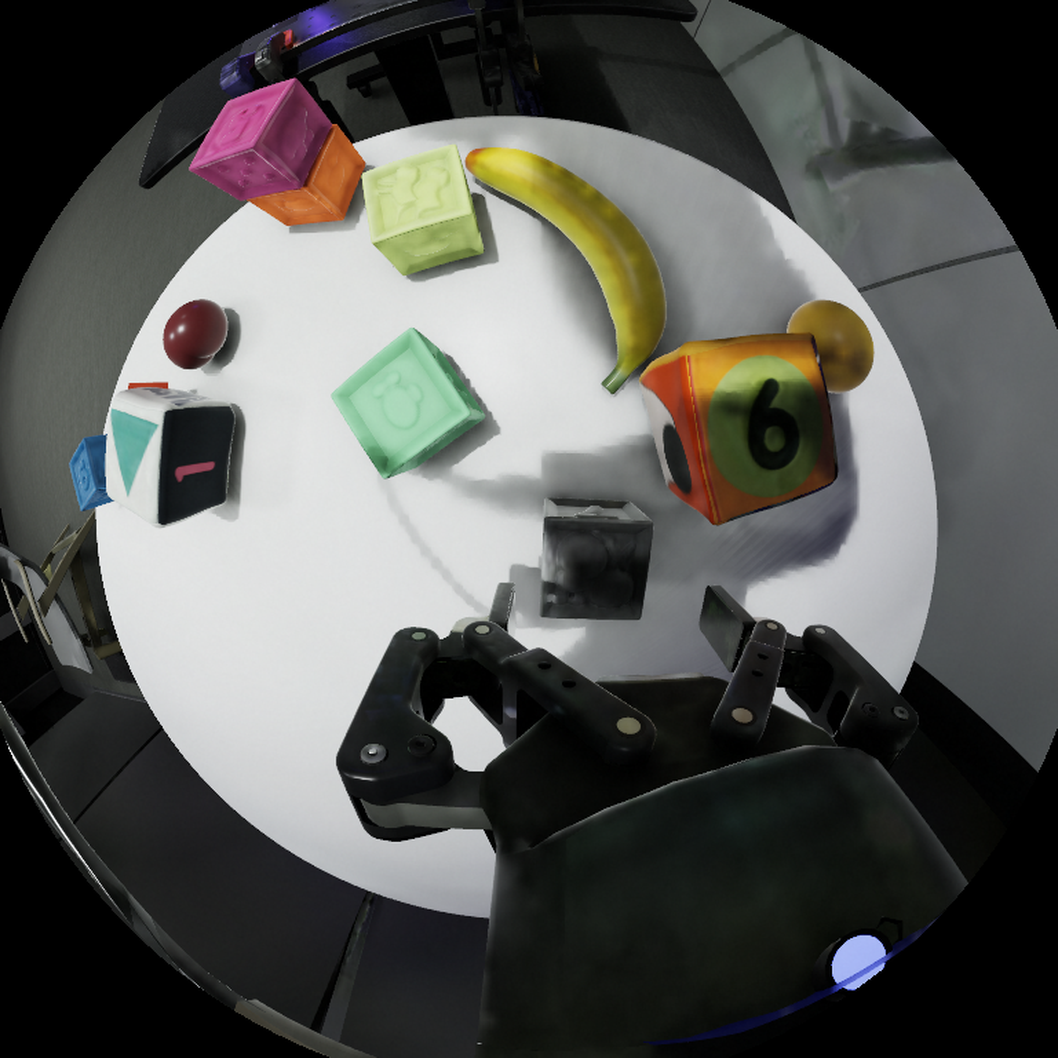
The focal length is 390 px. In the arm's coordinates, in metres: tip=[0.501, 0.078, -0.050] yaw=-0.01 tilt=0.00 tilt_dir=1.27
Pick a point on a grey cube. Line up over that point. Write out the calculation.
Grey cube: at (586, 548)
Where the gripper would land: (601, 574)
Offset right in the image ≈ -0.008 m
Offset up in the image ≈ 0.014 m
Image right, in the arm's axes = (cos(yaw), sin(yaw)) = (cos(-0.01), sin(-0.01)) = (1.000, -0.010)
Image up, in the arm's axes = (-sin(yaw), cos(yaw)) = (0.010, 1.000)
Move = offset right * image right + offset up * image up = -0.008 * (1.000, -0.010) + 0.014 * (0.010, 1.000) = (-0.008, 0.014) m
Target = tip + move = (0.501, 0.078) + (-0.008, 0.014) = (0.493, 0.092) m
Distance to move = sqrt((-0.008)^2 + 0.014^2) = 0.016 m
Lined up before moving (within 0.02 m)? 0.016 < 0.02, so yes
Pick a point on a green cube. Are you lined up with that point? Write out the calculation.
Green cube: at (390, 413)
Where the gripper would land: (601, 574)
Offset right in the image ≈ -0.105 m
Offset up in the image ≈ 0.078 m
Image right, in the arm's axes = (cos(yaw), sin(yaw)) = (cos(-0.01), sin(-0.01)) = (1.000, -0.010)
Image up, in the arm's axes = (-sin(yaw), cos(yaw)) = (0.010, 1.000)
Move = offset right * image right + offset up * image up = -0.105 * (1.000, -0.010) + 0.078 * (0.010, 1.000) = (-0.104, 0.079) m
Target = tip + move = (0.501, 0.078) + (-0.104, 0.079) = (0.397, 0.157) m
Distance to move = sqrt((-0.104)^2 + 0.079^2) = 0.131 m
Lined up (within 0.02 m)? 0.131 >= 0.02, so no
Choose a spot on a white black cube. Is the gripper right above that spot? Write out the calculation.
White black cube: at (182, 437)
Where the gripper would land: (601, 574)
Offset right in the image ≈ -0.255 m
Offset up in the image ≈ 0.077 m
Image right, in the arm's axes = (cos(yaw), sin(yaw)) = (cos(-0.01), sin(-0.01)) = (1.000, -0.010)
Image up, in the arm's axes = (-sin(yaw), cos(yaw)) = (0.010, 1.000)
Move = offset right * image right + offset up * image up = -0.255 * (1.000, -0.010) + 0.077 * (0.010, 1.000) = (-0.254, 0.080) m
Target = tip + move = (0.501, 0.078) + (-0.254, 0.080) = (0.247, 0.158) m
Distance to move = sqrt((-0.254)^2 + 0.080^2) = 0.266 m
Lined up (within 0.02 m)? 0.266 >= 0.02, so no
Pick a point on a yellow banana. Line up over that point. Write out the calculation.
Yellow banana: at (531, 182)
Where the gripper would land: (601, 574)
Offset right in the image ≈ -0.040 m
Offset up in the image ≈ 0.217 m
Image right, in the arm's axes = (cos(yaw), sin(yaw)) = (cos(-0.01), sin(-0.01)) = (1.000, -0.010)
Image up, in the arm's axes = (-sin(yaw), cos(yaw)) = (0.010, 1.000)
Move = offset right * image right + offset up * image up = -0.040 * (1.000, -0.010) + 0.217 * (0.010, 1.000) = (-0.038, 0.217) m
Target = tip + move = (0.501, 0.078) + (-0.038, 0.217) = (0.463, 0.295) m
Distance to move = sqrt((-0.038)^2 + 0.217^2) = 0.220 m
Lined up before moving (within 0.02 m)? 0.220 >= 0.02, so no
